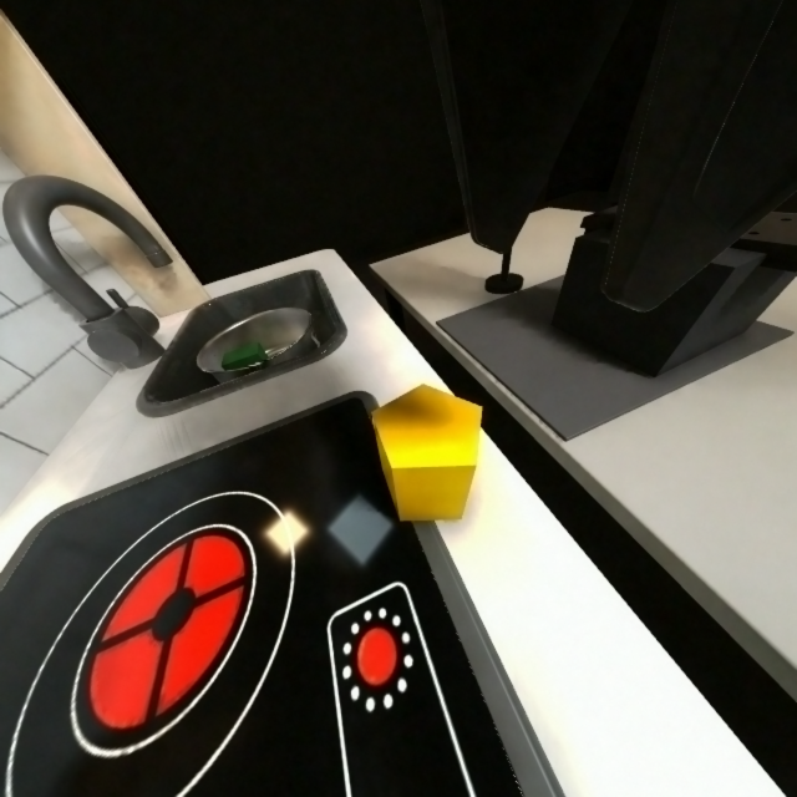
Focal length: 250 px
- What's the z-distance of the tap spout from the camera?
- 200 millimetres
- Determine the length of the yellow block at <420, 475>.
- 52 millimetres
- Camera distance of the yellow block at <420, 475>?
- 75 millimetres
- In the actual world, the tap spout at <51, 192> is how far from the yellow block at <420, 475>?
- 364 millimetres
